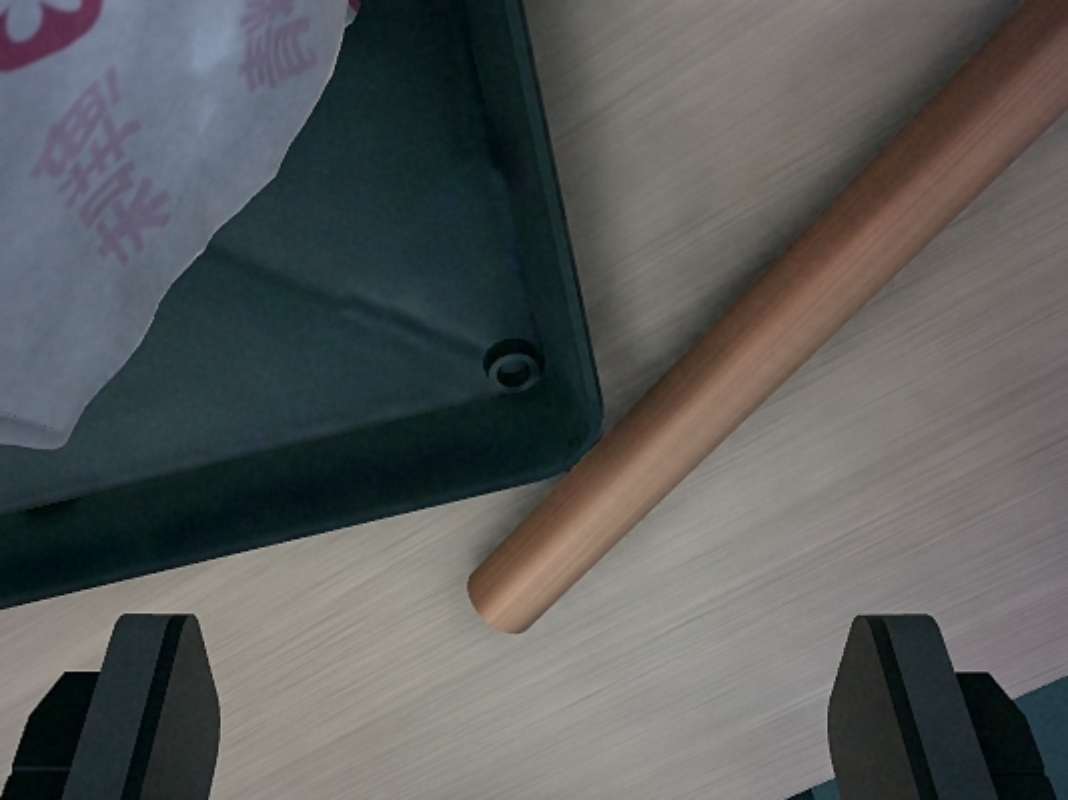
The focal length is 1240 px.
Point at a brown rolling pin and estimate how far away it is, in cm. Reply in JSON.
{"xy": [960, 159], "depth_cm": 27.2}
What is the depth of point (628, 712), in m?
0.434
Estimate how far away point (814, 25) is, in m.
0.271
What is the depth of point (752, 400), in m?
0.310
